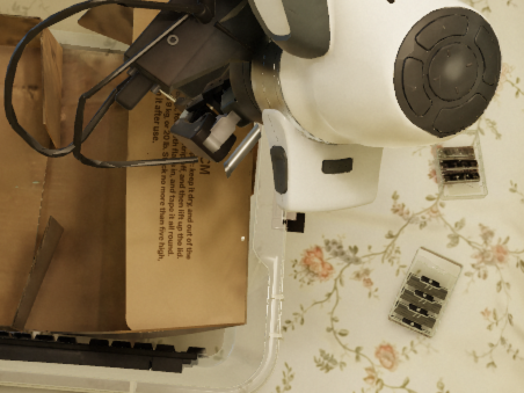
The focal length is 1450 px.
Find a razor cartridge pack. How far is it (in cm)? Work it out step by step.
Location: (434, 291)
Opposite edges: (409, 330), (441, 254)
Span in the image = √((441 - 409)² + (330 - 254)²) = 82 px
Physical span ≈ 7.9 cm
Distance from the camera = focal length · physical span / span in the image = 1450 · 7.9 / 82 = 139.7 cm
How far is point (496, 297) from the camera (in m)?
1.365
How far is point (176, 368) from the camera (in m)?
1.231
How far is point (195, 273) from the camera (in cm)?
113.9
